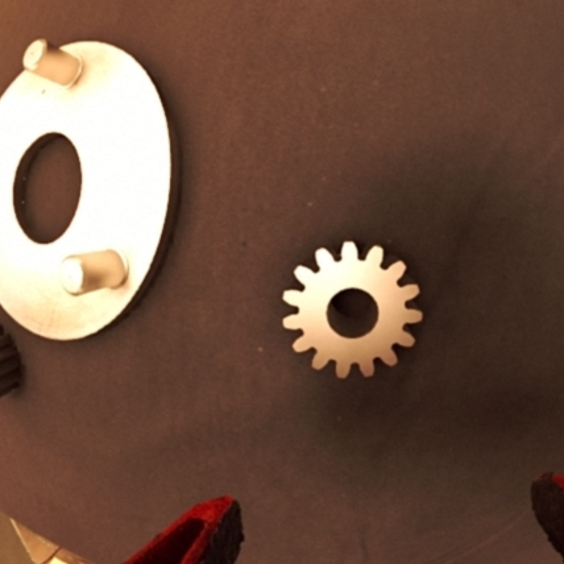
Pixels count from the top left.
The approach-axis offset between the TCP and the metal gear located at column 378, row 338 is four centimetres.
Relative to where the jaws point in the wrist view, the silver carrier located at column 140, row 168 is nine centimetres up.
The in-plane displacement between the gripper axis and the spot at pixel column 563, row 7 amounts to nine centimetres right and seventeen centimetres up.
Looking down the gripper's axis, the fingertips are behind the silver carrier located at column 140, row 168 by six centimetres.
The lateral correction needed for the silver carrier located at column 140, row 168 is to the left.
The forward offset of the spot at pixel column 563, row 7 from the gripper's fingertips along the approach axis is five centimetres.
